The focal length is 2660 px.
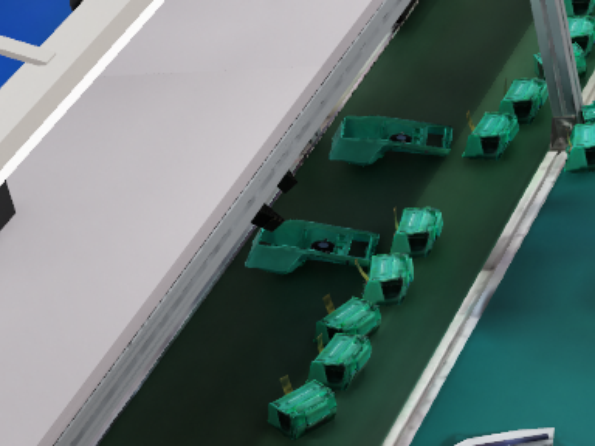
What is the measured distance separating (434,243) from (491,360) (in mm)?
366

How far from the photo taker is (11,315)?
286.8 centimetres

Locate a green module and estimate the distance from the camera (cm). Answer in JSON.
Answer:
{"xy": [386, 276], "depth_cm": 371.2}

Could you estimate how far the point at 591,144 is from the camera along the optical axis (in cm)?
391.5

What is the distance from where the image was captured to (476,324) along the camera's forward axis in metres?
3.623

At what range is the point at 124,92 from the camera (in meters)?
3.326

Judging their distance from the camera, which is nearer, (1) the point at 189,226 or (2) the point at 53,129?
(1) the point at 189,226

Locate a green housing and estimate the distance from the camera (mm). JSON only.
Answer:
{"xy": [276, 257], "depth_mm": 3853}

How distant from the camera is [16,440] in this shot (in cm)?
263.1

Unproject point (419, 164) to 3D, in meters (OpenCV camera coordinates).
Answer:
(0.187, -0.090, 4.094)

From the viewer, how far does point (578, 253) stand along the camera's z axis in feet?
12.257

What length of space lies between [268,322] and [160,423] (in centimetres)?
26.4

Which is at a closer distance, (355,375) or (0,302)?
(0,302)

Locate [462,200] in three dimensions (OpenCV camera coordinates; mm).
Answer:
(246, -34, 3962)

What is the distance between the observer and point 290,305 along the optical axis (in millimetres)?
3789

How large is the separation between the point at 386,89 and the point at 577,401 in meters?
1.078

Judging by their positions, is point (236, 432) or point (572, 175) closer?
point (236, 432)

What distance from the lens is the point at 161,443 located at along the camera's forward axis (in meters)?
3.534

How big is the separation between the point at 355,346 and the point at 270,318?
0.760 ft
